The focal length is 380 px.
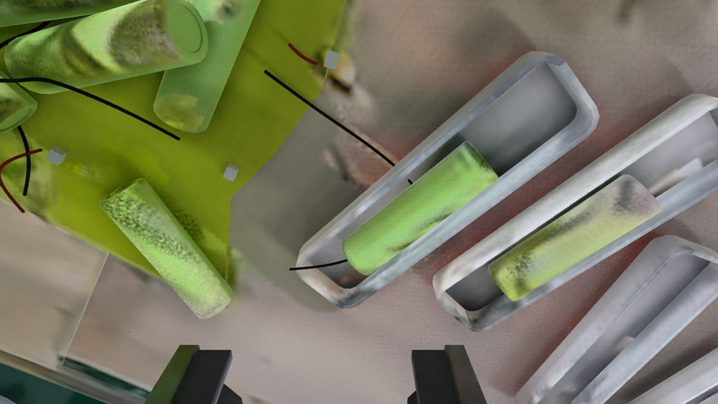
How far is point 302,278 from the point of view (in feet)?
0.431

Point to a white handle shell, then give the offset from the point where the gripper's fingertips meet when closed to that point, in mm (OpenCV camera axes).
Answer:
[599, 360], offset (111, 27, 71)

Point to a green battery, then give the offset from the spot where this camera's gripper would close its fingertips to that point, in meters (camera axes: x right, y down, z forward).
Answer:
[186,264], offset (-0.049, -0.020, 0.035)

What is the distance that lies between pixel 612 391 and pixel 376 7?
0.574 ft

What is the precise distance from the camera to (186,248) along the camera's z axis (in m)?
0.127

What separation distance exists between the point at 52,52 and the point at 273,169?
6.2 cm

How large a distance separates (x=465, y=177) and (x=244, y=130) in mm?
68

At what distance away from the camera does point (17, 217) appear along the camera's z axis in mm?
135

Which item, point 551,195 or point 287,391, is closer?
point 551,195

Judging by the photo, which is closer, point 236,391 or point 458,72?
point 458,72

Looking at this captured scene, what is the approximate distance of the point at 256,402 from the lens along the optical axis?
0.183 meters

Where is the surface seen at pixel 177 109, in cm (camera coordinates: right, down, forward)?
(-4.8, -2.4, 10.0)

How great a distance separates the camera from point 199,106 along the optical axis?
102mm

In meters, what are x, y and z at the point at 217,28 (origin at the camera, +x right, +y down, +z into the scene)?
(-0.034, -0.042, 0.092)

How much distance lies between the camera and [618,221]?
11.4 centimetres

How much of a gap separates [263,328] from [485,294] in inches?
3.60

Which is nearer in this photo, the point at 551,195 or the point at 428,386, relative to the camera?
the point at 428,386

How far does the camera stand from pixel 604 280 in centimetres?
14.8

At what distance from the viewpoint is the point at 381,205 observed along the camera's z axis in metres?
0.128
